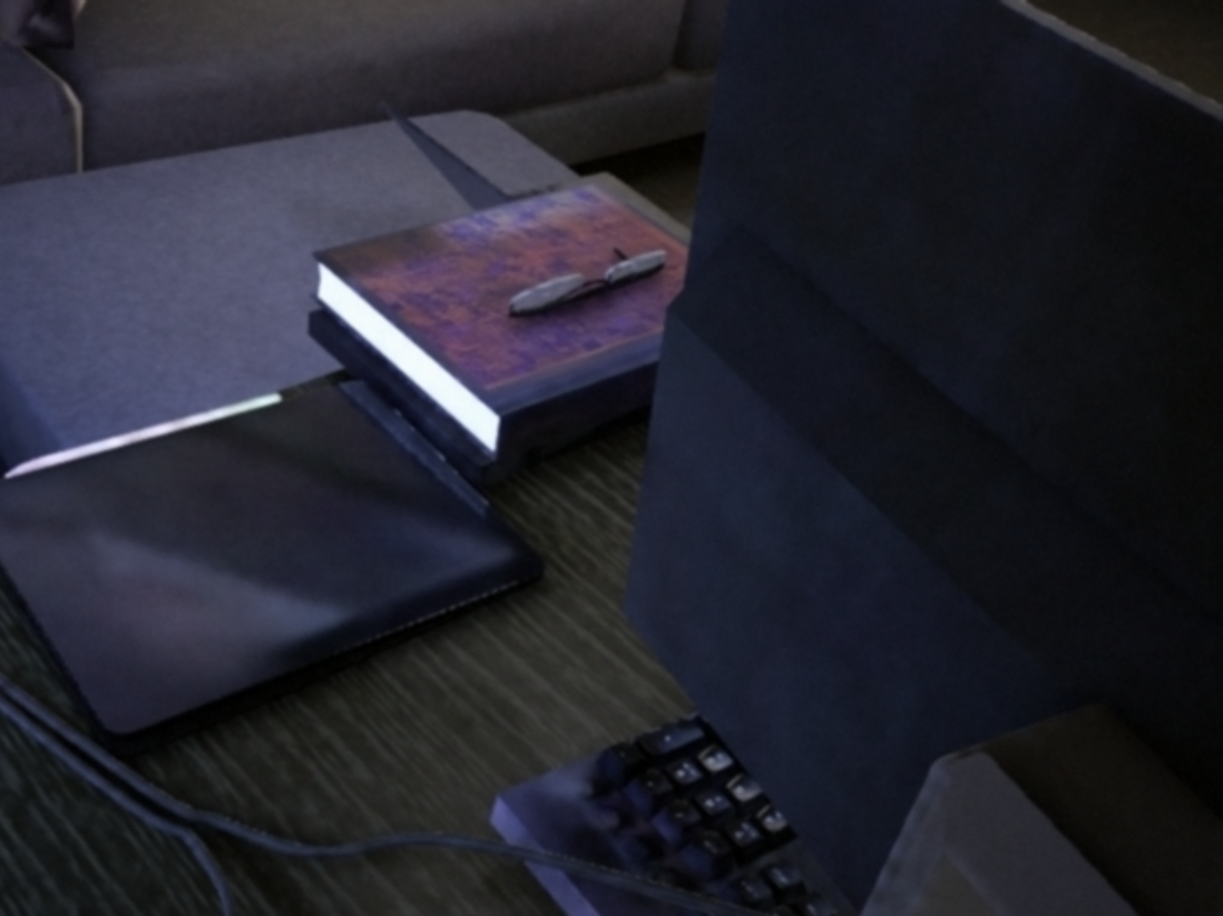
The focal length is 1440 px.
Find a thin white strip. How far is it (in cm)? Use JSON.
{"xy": [35, 463], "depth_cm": 78.1}
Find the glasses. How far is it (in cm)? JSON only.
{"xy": [528, 305], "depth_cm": 87.8}
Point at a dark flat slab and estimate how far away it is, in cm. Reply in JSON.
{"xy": [153, 534], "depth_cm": 75.1}
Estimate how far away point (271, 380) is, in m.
1.380
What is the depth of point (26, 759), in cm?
64.1
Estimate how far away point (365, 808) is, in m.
0.645
